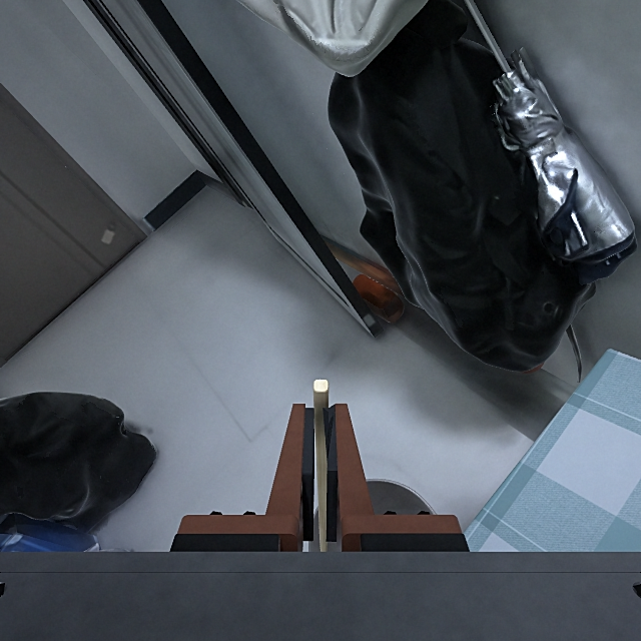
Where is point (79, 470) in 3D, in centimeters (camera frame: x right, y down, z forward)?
(-56.0, 34.8, 126.3)

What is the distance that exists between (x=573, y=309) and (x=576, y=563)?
0.584 meters

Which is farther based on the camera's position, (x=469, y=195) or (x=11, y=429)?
(x=11, y=429)

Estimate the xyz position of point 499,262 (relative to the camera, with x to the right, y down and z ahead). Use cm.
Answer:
(19.8, -6.4, 60.2)

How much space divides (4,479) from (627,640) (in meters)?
1.306

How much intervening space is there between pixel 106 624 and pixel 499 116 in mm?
548

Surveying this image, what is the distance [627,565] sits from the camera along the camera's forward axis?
109 mm

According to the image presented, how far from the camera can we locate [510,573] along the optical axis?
0.351 ft

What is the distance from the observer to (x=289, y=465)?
0.502ft

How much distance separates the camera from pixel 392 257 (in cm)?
86.3

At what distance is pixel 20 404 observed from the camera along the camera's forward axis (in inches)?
48.73

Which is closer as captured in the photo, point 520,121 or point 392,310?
point 520,121

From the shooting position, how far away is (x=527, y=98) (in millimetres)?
510

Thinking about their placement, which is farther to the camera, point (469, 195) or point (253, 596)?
point (469, 195)

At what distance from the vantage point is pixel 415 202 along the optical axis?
1.827ft

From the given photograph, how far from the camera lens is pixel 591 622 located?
97 millimetres

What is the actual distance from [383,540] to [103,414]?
1.389 metres

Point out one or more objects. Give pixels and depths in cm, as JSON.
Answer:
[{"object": "black bag", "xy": [438, 173], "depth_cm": 52.0}, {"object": "silver umbrella", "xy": [573, 177], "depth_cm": 51.5}, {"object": "black-framed glass door", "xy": [147, 34], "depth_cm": 103.3}]
